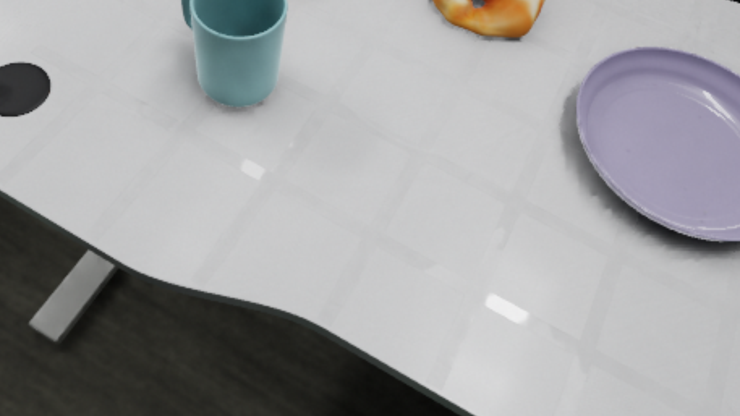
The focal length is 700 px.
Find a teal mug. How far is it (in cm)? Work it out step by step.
Pixel: (216, 10)
Edges: (194, 39), (283, 35)
Size in pixels = √((283 − 194)² + (39 − 35)²) = 89 px
True size ≈ 7.1 cm
Depth = focal length × true size ÷ size in pixels = 700 × 7.1 ÷ 89 = 55.8 cm
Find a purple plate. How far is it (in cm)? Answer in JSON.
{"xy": [642, 140], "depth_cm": 62.6}
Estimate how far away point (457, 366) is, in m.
0.500
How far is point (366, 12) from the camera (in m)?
0.694
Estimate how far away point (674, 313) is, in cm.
53.7
